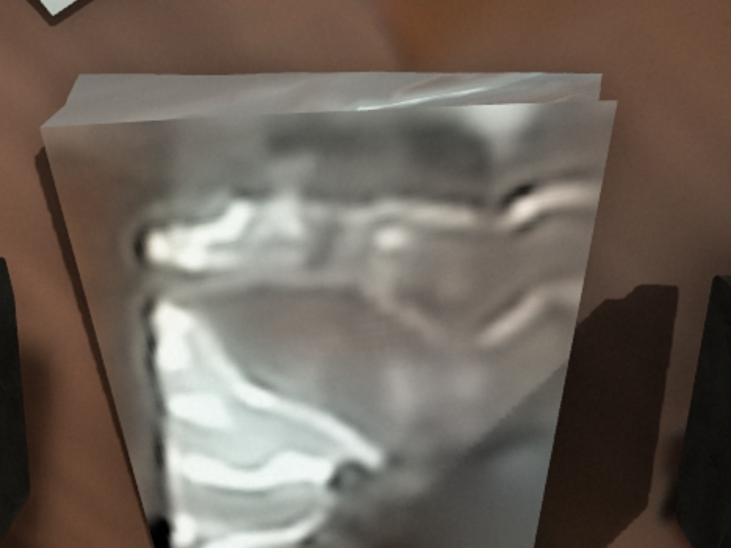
<question>Are the camera and the silvery plastic sleeve at pixel 385,334 separated by more than 0.18 m? Yes or no?</question>
<answer>No.</answer>
<question>Compute the depth of point 174,118 in camera coordinates.</question>
<answer>0.077 m.</answer>
<question>Tell me the distance from the camera to point 301,268.</question>
<answer>0.083 m.</answer>
<question>Give me the direct distance from point 481,483 to the silvery plastic sleeve at pixel 385,334.</question>
<answer>0.020 m.</answer>
<question>Quick one: depth of point 481,483?</question>
<answer>0.092 m.</answer>
<question>Give me the range from the camera to point 183,368.</question>
<answer>0.087 m.</answer>
<question>Would point 465,503 be more than 0.16 m from the camera in this shot? Yes or no?</question>
<answer>No.</answer>
<question>Estimate, in the real 3D scene, the distance from point 174,118 to point 608,107.</question>
<answer>0.037 m.</answer>
